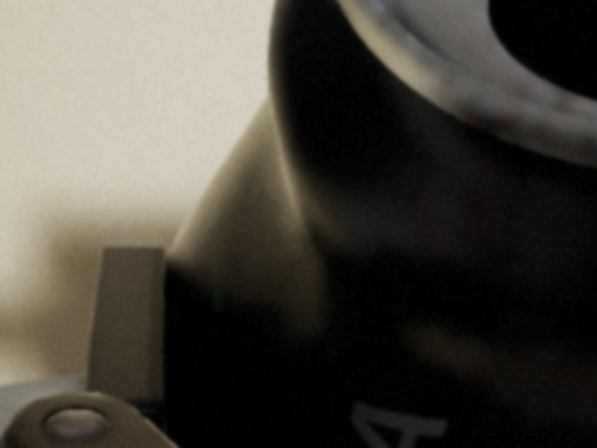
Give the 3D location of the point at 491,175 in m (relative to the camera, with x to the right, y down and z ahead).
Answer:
(0.013, -0.003, 0.106)

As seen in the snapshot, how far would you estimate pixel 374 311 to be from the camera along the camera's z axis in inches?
4.61

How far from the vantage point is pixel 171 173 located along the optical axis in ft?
0.869

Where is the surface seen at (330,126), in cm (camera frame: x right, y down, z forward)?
(0.2, -0.7, 11.5)

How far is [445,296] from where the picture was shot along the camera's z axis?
4.34 inches

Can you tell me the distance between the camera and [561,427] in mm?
115

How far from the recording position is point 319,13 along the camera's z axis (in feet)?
0.386

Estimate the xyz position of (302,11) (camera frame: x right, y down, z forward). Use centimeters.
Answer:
(0.0, -1.7, 12.0)

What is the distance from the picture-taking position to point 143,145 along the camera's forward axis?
0.871ft

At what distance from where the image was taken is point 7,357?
271mm

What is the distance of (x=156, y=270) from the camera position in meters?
0.153

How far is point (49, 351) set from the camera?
0.270 m
